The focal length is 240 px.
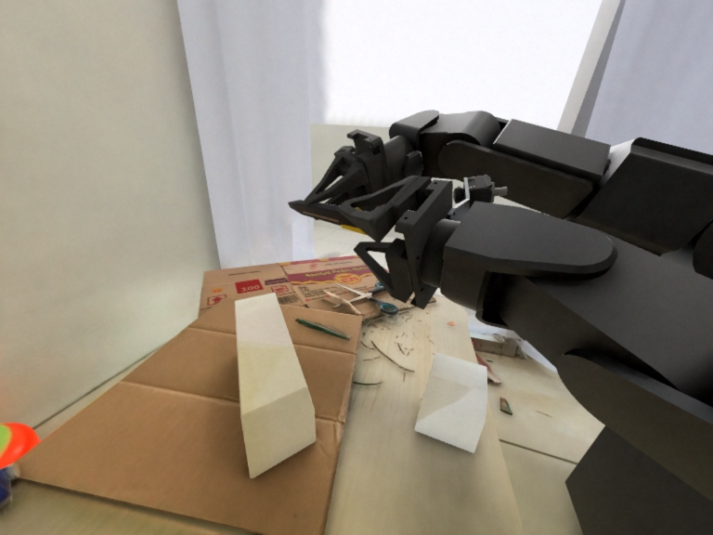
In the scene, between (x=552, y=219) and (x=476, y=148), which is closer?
(x=552, y=219)

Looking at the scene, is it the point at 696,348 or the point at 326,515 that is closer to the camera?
the point at 696,348

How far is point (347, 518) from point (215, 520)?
0.091 metres

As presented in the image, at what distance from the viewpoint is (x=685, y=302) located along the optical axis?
0.106 meters

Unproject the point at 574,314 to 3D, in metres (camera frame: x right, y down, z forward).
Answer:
(0.107, 0.023, 0.116)

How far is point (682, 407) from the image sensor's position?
0.083m

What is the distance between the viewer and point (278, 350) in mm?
210

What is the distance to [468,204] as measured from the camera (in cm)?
22.2

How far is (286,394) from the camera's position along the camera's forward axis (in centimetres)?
17.2

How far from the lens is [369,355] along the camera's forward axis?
1.072ft

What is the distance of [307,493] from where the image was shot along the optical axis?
7.09 inches

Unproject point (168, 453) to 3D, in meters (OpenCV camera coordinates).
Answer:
(-0.156, 0.154, 0.196)

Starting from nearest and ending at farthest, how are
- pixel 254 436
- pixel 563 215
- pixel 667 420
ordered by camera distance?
pixel 667 420
pixel 254 436
pixel 563 215

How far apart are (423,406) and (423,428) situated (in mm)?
29

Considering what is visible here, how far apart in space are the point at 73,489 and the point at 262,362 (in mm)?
152

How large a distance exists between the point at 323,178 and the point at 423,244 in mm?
180

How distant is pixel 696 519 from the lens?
20.8cm
